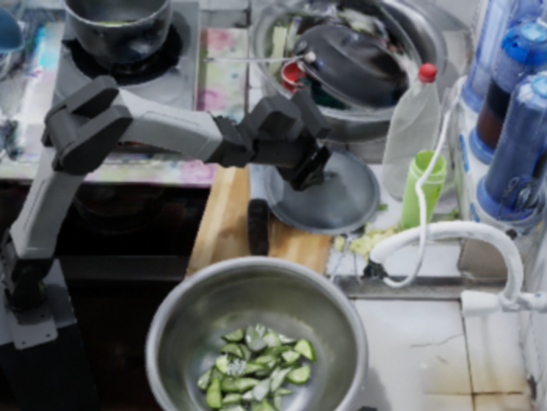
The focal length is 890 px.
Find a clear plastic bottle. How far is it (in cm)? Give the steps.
Pixel: (422, 113)
Endpoints: (388, 133), (435, 144)
Apparent size = sqrt((435 - 388)**2 + (144 - 133)**2) = 48 px
Physical size ~ 8.6 cm
Depth = focal length * physical size / apparent size = 890 * 8.6 / 48 = 159.5 cm
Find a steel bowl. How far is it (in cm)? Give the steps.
Pixel: (336, 334)
Endpoints: (156, 399), (352, 305)
Apparent size = sqrt((352 - 156)**2 + (399 - 305)**2) = 217 px
Physical size ~ 34.3 cm
Depth = focal length * physical size / apparent size = 890 * 34.3 / 217 = 140.7 cm
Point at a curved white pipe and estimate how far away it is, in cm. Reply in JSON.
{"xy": [485, 232], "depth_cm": 117.1}
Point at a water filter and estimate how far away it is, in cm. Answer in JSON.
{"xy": [521, 132], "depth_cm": 133.5}
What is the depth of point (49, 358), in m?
1.58
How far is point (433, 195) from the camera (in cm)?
157.0
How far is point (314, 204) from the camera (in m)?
1.65
